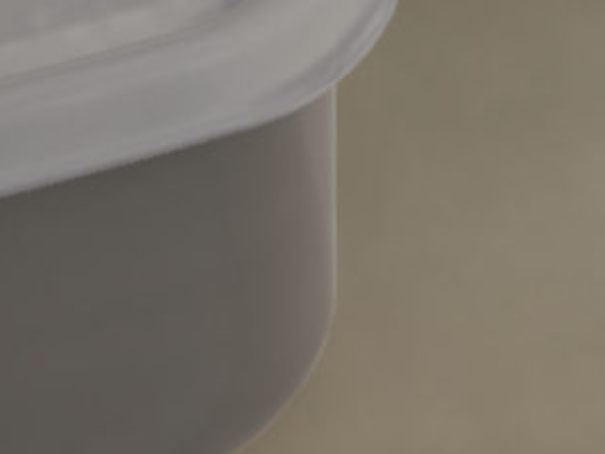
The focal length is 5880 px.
From where the picture was taken, the spot at pixel column 509, row 69 is about 59.2cm away.
The estimated distance from the spot at pixel column 600, row 217 to the spot at pixel column 492, row 61 is 2.4cm.
Along the camera's viewing axis, the spot at pixel column 317, row 421 is 56.2cm out.
The distance between the lens and the spot at pixel column 492, row 61 is 59.3cm.
distance from the spot at pixel column 448, row 136 to the spot at pixel column 509, row 69 is roughly 1.1cm
